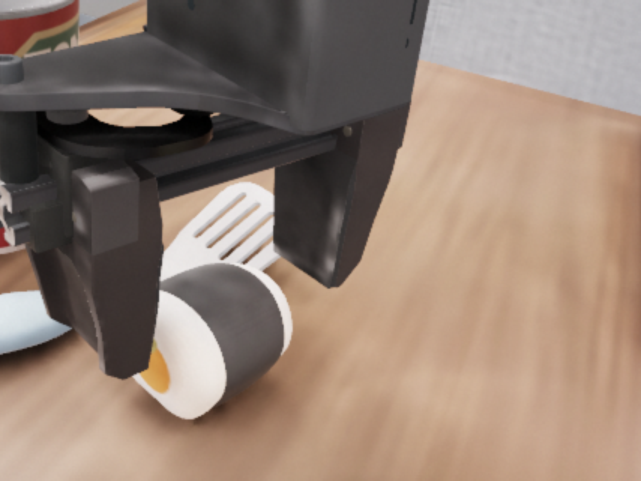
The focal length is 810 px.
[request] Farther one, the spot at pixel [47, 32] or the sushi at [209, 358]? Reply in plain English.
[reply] Probably the spot at pixel [47, 32].
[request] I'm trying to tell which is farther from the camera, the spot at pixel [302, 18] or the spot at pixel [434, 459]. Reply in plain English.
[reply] The spot at pixel [434, 459] is more distant.
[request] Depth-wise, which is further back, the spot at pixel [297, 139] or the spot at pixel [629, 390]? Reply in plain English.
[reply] I think the spot at pixel [629, 390].
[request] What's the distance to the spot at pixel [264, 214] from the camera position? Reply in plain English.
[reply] 9.9in or so.
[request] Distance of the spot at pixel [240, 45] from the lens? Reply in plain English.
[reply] It's 5.4in away.
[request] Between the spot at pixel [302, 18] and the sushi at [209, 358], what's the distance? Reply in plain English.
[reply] I'd say 3.3in.
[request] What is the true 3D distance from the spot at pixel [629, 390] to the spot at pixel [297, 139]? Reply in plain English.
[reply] 4.8in or so.
